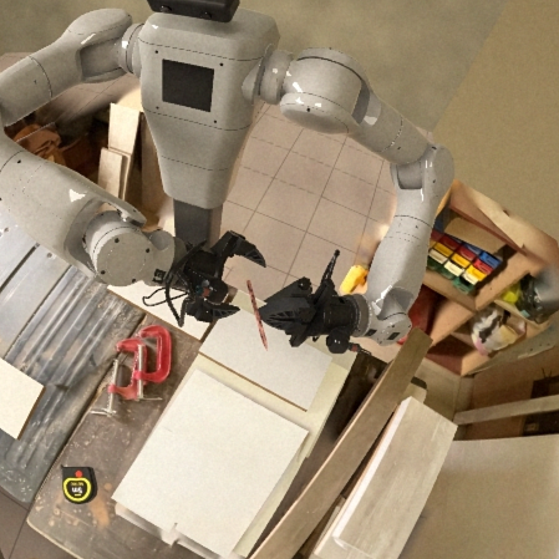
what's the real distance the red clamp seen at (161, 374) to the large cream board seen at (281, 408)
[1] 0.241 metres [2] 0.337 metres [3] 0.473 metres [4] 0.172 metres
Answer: [1] 0.241 metres
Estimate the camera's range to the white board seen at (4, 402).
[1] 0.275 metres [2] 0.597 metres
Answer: [2] 0.597 metres
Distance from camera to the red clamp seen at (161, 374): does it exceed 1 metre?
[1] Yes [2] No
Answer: [2] No
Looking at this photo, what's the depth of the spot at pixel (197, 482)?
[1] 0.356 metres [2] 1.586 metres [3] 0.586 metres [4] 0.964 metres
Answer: [3] 0.586 metres
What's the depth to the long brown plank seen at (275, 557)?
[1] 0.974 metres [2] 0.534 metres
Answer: [2] 0.534 metres
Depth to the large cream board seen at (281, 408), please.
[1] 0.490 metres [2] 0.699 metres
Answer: [2] 0.699 metres
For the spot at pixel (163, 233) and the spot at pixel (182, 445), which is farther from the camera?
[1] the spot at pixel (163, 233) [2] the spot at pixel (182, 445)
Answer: [2] the spot at pixel (182, 445)
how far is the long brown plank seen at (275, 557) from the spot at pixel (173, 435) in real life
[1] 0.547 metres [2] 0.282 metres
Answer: [2] 0.282 metres
